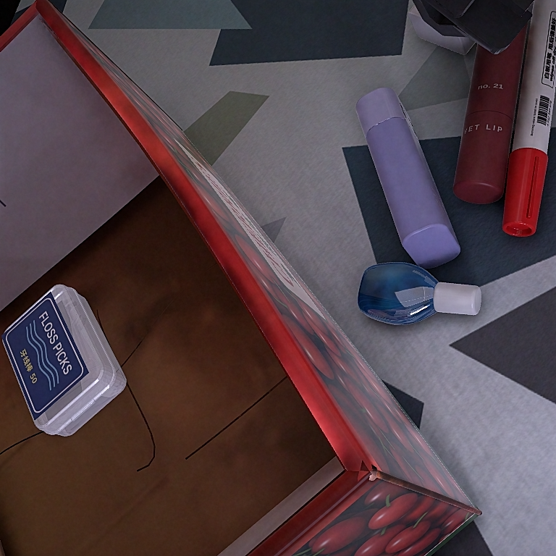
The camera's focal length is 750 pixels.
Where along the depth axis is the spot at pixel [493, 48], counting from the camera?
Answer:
29.4 cm
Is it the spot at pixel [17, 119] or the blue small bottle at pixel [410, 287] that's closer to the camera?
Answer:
the blue small bottle at pixel [410, 287]
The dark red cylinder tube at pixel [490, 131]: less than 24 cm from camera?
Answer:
no
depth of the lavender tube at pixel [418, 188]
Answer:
32.8 cm
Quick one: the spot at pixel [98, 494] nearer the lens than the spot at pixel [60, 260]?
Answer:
yes
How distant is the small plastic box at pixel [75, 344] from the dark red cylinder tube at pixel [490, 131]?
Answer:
23.5 cm
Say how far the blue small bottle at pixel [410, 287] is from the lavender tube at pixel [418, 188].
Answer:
4.4 cm
